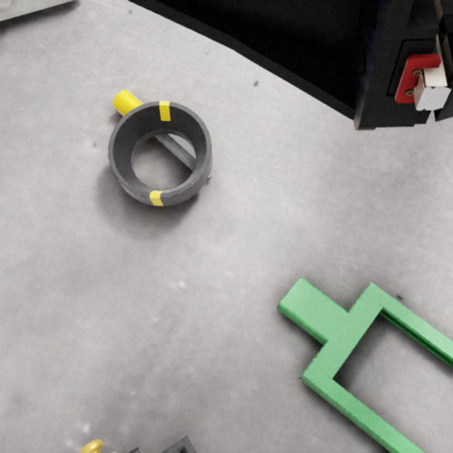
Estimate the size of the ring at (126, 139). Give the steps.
Real size ≈ 6.2 cm
Edges: (108, 153), (213, 153)
Apparent size = 213 − 108 = 105 px
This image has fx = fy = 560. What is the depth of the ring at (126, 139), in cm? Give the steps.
Distance from the camera = focal length × real size ÷ apparent size = 560 × 6.2 ÷ 105 = 33.1 cm
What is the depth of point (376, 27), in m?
0.13
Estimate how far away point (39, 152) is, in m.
0.36
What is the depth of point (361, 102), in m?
0.15
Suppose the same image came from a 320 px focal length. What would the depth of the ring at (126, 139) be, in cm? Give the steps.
Distance from the camera = focal length × real size ÷ apparent size = 320 × 6.2 ÷ 105 = 18.9 cm
